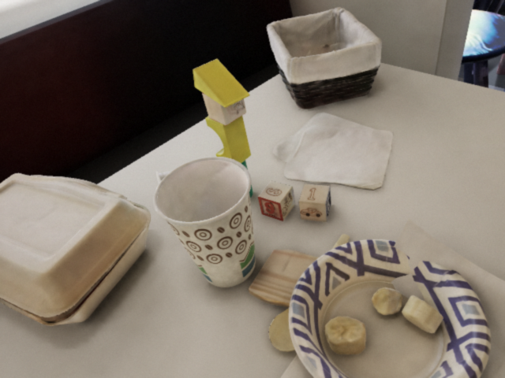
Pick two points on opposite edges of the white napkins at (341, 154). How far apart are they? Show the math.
Physical span: about 12.3 cm
Opposite edges: (296, 149), (388, 161)
Span in the image = sqrt((388 - 296)^2 + (161 - 149)^2) = 93 px
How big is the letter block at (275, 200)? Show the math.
Physical span: about 4.2 cm
Opposite edges: (270, 217), (282, 183)
Span in the image = sqrt((282 - 270)^2 + (217 - 183)^2) = 36 px
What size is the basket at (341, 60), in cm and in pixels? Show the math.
Physical span: about 16.0 cm
Opposite edges: (278, 68), (381, 44)
Span in the image = sqrt((381 - 278)^2 + (68 - 44)^2) = 106 px
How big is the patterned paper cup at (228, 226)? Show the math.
Physical span: about 12.5 cm
Opposite edges: (182, 164), (255, 262)
Span in the image = sqrt((255 - 182)^2 + (262 - 164)^2) = 122 px
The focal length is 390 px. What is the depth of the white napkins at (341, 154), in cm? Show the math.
Distance = focal length * physical span / span in the image = 390 * 12.3 / 93 = 51.6 cm
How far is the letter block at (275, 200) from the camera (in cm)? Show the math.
Distance = focal length * physical span / span in the image = 390 * 4.2 / 36 = 45.5 cm
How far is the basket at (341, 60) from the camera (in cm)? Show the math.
Distance = focal length * physical span / span in the image = 390 * 16.0 / 106 = 58.9 cm
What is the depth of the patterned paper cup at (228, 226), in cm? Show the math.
Distance = focal length * physical span / span in the image = 390 * 12.5 / 122 = 40.0 cm
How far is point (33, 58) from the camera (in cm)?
92.3
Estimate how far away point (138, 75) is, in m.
1.088
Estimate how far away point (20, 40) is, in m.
0.906
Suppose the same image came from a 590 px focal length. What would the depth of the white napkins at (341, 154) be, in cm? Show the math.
Distance = focal length * physical span / span in the image = 590 * 12.3 / 93 = 78.0 cm
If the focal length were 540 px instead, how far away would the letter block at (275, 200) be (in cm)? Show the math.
Distance = focal length * physical span / span in the image = 540 * 4.2 / 36 = 63.0 cm
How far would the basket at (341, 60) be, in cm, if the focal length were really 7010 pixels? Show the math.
Distance = focal length * physical span / span in the image = 7010 * 16.0 / 106 = 1058.1 cm
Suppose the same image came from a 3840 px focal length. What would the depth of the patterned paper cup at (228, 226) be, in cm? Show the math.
Distance = focal length * physical span / span in the image = 3840 * 12.5 / 122 = 393.4 cm
